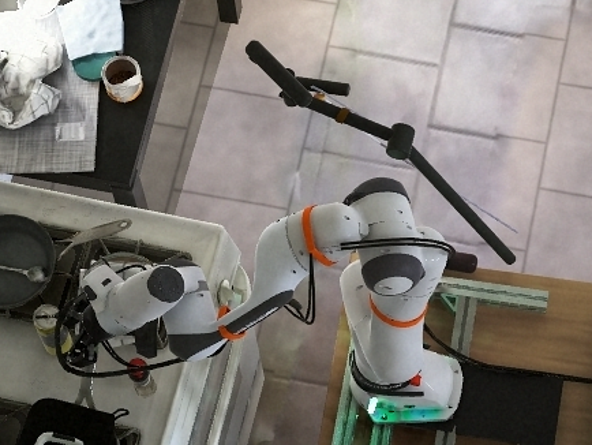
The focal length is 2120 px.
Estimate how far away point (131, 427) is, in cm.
419.4
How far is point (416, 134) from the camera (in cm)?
545.2
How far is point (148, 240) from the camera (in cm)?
437.3
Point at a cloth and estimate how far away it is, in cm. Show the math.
Position in the image: (81, 25)
Opposite edges: (61, 27), (122, 17)
Apparent size = √((122 - 61)² + (27 - 17)²) = 62 px
True size ≈ 13.9 cm
Depth = focal length × true size / apparent size = 2120 × 13.9 / 62 = 475.3 cm
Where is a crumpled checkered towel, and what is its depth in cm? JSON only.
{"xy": [11, 86], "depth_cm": 467.0}
